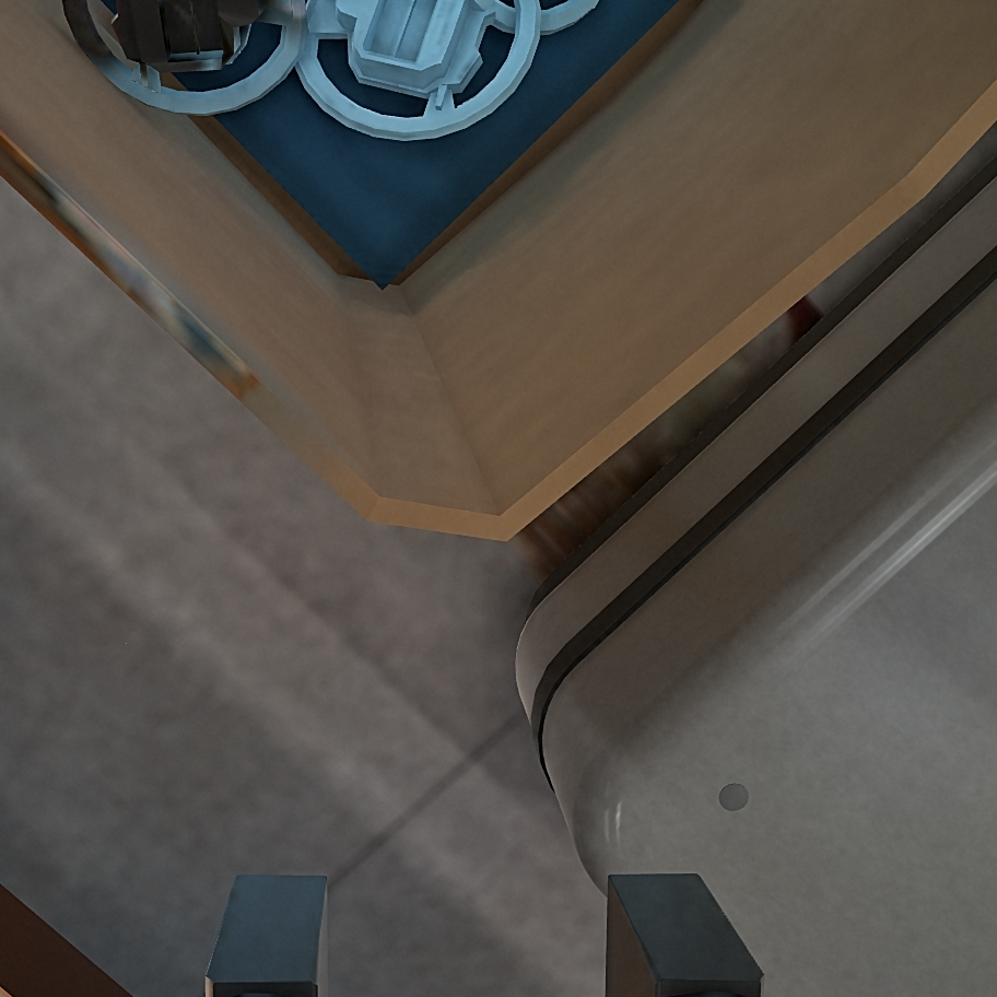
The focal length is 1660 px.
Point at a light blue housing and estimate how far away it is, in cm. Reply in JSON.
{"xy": [454, 32], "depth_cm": 68.4}
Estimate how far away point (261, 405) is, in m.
0.463
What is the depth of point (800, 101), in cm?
58.0
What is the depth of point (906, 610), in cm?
64.3
